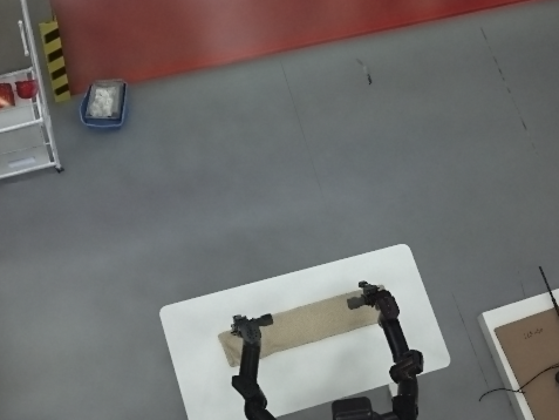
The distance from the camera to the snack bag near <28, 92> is 5.0 m.
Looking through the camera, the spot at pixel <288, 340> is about 4.3 m away.
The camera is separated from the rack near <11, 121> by 4.9 m.
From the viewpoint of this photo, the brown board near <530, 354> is 5.1 m away.
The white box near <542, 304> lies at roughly 5.3 m from the camera.
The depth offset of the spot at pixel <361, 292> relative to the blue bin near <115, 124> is -1.0 m.
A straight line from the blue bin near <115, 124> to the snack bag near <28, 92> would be 0.6 m long.
